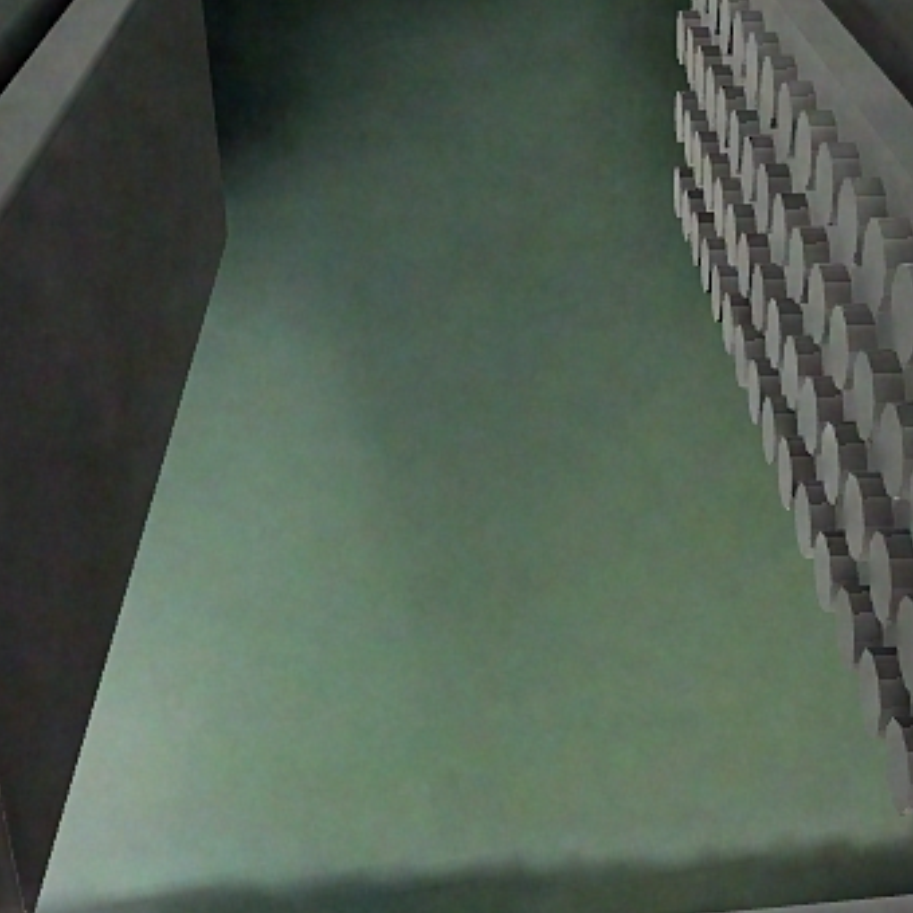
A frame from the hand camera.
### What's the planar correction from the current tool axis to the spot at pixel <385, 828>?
Left: 0.6 centimetres, down: 6.5 centimetres.

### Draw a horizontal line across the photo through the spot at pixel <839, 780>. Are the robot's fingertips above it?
Yes.

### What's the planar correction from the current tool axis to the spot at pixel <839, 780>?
Right: 3.2 centimetres, down: 6.1 centimetres.

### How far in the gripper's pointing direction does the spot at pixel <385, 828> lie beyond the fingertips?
0.8 centimetres.

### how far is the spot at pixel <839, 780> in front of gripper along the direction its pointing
0.8 centimetres.

